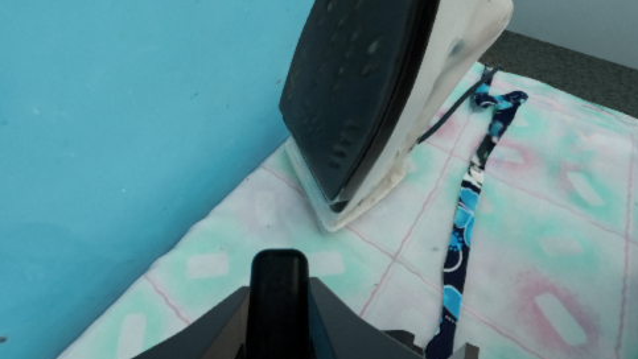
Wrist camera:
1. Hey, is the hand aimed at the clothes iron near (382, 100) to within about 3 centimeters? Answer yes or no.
no
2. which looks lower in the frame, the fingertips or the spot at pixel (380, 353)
the spot at pixel (380, 353)
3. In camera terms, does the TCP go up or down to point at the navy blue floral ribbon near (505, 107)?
up
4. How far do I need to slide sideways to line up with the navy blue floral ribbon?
27.9 centimeters to the right
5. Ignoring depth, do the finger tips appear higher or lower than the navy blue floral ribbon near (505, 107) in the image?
lower
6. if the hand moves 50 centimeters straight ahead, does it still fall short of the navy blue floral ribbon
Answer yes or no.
no
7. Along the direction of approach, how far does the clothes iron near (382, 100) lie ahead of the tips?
around 10.0 centimeters
